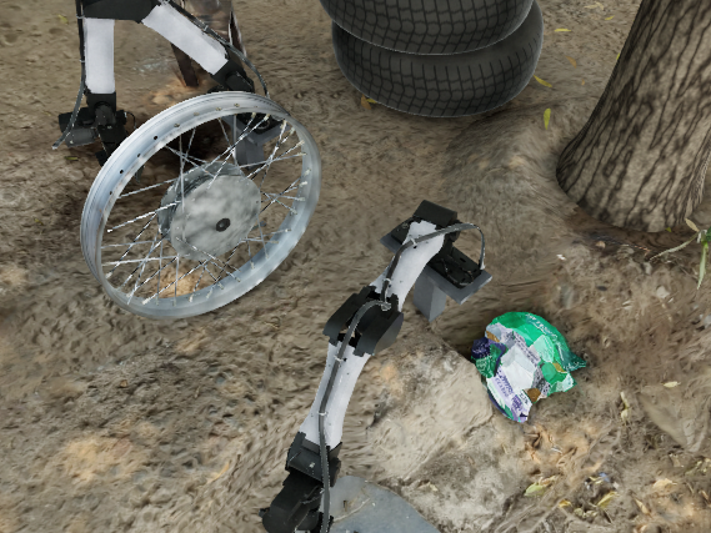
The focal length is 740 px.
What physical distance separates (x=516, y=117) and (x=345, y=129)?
1.478 ft

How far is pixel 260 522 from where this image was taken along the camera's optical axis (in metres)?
1.433

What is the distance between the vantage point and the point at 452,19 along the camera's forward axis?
178.0cm

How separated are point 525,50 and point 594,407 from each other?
0.951 meters

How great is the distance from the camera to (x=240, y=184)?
56.17 inches

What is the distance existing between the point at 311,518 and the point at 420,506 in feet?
0.860

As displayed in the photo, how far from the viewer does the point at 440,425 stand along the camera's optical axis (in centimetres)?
151.4

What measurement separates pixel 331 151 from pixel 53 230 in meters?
0.692

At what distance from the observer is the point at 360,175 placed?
6.173 feet

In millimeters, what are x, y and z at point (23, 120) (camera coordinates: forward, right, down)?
(2016, -858, -377)

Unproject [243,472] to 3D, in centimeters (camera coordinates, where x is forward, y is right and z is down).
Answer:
(141.5, -21.0, 39.4)

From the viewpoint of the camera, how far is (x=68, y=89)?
6.874 feet

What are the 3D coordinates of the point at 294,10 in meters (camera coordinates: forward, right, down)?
(2.358, -0.182, -0.793)

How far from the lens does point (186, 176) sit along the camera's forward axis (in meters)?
1.394

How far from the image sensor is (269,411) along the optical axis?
144.1 centimetres

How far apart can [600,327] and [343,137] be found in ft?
2.714

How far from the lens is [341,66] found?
6.815 ft
